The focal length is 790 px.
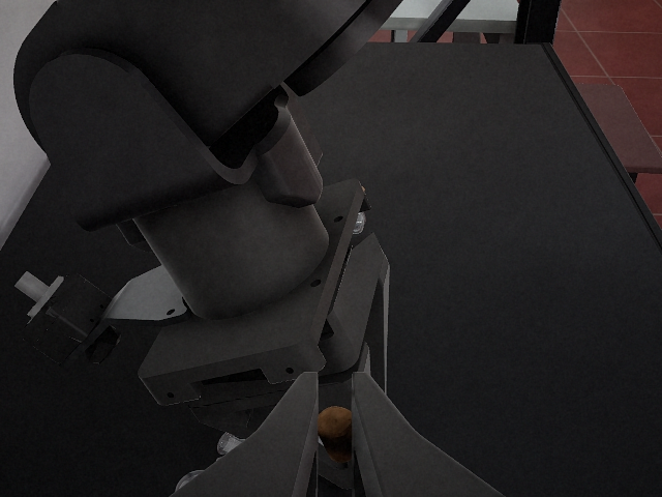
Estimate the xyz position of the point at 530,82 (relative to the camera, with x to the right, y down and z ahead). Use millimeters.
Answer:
(169, -141, 671)

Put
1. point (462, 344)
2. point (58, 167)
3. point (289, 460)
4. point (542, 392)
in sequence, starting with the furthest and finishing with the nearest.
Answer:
point (462, 344) → point (542, 392) → point (58, 167) → point (289, 460)

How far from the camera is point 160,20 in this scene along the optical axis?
21.0 cm

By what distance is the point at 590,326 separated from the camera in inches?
16.34

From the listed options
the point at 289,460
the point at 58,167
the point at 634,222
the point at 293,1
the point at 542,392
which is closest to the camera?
the point at 289,460

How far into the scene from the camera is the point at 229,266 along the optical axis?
0.838 feet

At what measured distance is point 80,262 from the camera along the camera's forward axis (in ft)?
1.48

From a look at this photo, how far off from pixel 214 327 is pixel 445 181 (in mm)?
300

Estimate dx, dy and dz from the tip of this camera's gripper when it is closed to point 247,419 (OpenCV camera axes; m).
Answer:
(-0.031, 0.034, 0.139)

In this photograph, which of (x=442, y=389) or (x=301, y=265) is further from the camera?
(x=442, y=389)

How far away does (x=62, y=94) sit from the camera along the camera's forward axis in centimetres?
22.0

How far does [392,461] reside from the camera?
10.1 centimetres

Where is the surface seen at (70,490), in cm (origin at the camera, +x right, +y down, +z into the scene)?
(-10.7, 9.9, 32.5)

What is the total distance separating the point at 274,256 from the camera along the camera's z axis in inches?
10.18

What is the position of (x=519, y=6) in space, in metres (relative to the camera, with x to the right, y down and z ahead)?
(0.184, -0.236, 0.772)

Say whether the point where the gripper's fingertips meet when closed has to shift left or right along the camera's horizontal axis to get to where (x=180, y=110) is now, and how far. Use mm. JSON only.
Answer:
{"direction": "left", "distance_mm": 44}

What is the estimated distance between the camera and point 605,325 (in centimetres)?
41.6

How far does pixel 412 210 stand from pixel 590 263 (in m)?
0.11

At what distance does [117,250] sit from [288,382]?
0.23 metres

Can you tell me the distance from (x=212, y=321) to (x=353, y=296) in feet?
0.17

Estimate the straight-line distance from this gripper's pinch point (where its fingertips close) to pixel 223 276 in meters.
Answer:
0.12

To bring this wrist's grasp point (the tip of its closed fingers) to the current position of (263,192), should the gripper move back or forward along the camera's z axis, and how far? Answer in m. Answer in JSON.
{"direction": "forward", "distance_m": 0.102}

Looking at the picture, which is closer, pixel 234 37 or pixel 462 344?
pixel 234 37

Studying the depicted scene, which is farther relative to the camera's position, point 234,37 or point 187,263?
point 187,263

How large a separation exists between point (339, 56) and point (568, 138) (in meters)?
0.41

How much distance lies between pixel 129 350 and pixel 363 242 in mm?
152

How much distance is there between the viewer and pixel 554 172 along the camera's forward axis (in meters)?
0.55
